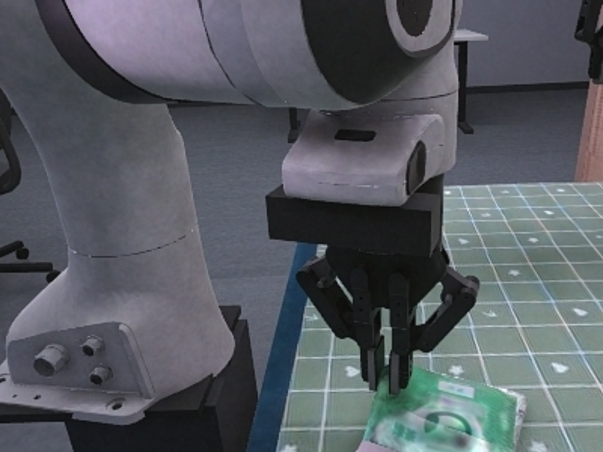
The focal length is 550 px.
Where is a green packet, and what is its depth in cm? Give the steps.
Location: (425, 424)
Edges: (372, 401), (514, 439)
Size in pixels = √((514 − 372)² + (439 − 401)²) = 147 px
True size ≈ 10.5 cm
Depth = focal length × true size / size in pixels = 550 × 10.5 / 147 = 39.3 cm
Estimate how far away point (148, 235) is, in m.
0.453
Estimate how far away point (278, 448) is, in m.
0.440
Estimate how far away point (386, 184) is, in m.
0.260
